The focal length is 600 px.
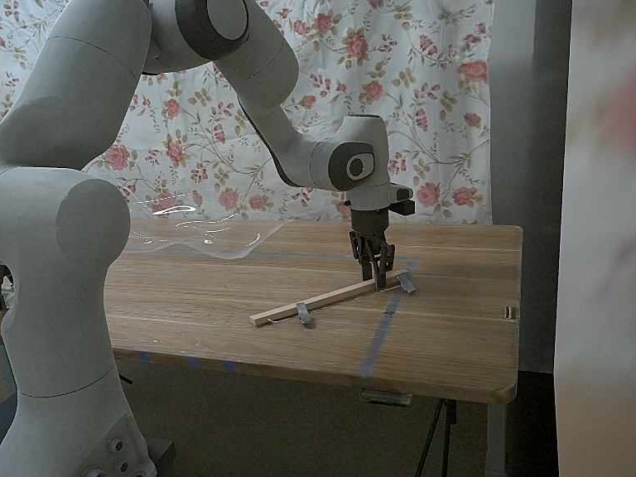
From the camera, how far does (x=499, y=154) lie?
2.171 metres

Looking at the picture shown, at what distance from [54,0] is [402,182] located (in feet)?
3.677

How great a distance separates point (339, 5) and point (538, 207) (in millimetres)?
1125

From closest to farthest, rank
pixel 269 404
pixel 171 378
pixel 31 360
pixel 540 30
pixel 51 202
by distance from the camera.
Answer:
pixel 51 202, pixel 31 360, pixel 540 30, pixel 269 404, pixel 171 378

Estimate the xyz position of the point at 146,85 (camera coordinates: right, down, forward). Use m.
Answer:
(-0.497, -0.444, 1.727)

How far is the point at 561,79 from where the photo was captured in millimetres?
2023

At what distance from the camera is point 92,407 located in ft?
2.227

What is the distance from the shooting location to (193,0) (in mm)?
706

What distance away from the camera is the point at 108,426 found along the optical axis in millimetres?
691

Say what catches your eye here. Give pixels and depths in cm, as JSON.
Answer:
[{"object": "wooden trouser hanger", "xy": [344, 292], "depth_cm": 118.5}, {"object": "clear plastic sheet", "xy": [213, 214], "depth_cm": 153.6}]

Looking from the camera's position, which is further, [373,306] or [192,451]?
[192,451]

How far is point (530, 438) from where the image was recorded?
80.55 inches

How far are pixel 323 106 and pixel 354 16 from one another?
24.0 cm

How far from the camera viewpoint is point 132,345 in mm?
1084

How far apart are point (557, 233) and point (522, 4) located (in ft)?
2.669

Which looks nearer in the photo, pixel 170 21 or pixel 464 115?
pixel 170 21

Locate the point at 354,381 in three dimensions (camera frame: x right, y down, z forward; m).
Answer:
(0.057, 0.225, 0.936)

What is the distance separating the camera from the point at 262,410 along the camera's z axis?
7.646ft
